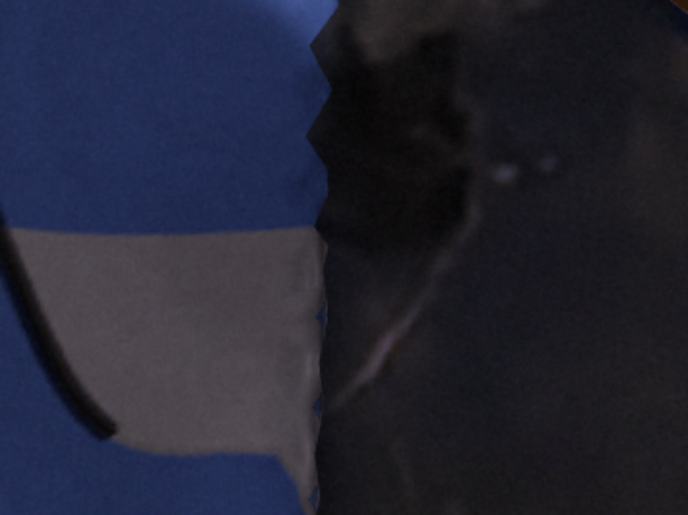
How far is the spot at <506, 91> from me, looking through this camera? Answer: Along the camera's viewing axis, the spot at <506, 91> is 30 cm out.
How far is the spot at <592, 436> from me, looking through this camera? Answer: Along the camera's viewing axis, the spot at <592, 436> is 30 cm out.
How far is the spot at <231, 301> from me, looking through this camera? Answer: Along the camera's viewing axis, the spot at <231, 301> is 29 cm out.
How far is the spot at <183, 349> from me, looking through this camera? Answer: Along the camera's viewing axis, the spot at <183, 349> is 29 cm out.
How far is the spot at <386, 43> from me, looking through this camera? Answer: Along the camera's viewing axis, the spot at <386, 43> is 30 cm out.
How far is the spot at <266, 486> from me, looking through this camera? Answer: Along the camera's viewing axis, the spot at <266, 486> is 29 cm out.
